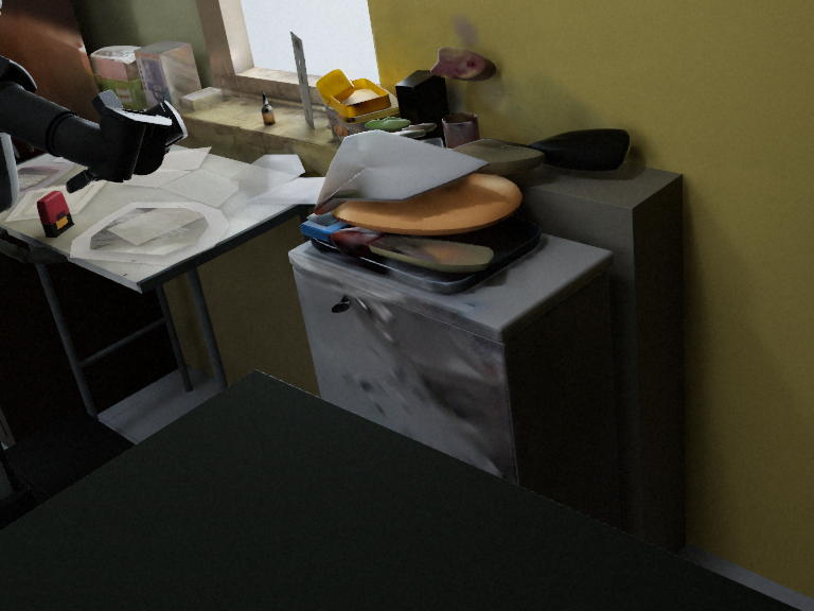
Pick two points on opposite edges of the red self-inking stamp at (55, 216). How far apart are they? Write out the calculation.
True size ≈ 9.2 cm
Endpoints: (47, 195), (61, 233)
Apparent size = √((61 - 47)² + (233 - 195)²) = 40 px
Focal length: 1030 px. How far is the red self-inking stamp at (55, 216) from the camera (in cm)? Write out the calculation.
Distance = focal length · true size / apparent size = 1030 · 9.2 / 40 = 236.9 cm
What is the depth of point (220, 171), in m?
2.568
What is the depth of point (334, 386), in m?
2.213
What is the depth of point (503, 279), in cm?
187.3
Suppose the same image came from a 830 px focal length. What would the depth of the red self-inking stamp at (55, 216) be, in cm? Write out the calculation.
Distance = focal length · true size / apparent size = 830 · 9.2 / 40 = 190.9 cm
